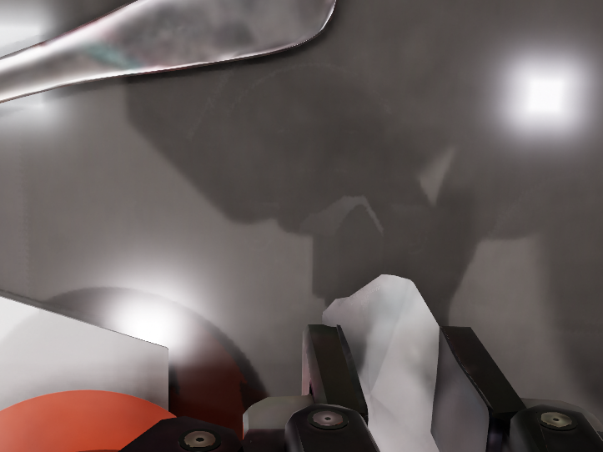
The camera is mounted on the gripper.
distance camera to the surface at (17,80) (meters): 0.176
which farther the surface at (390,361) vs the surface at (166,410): surface at (166,410)
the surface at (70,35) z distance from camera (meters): 0.176
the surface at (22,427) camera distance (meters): 0.174
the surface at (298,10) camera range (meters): 0.178
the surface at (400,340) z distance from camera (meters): 0.166
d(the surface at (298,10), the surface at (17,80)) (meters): 0.058
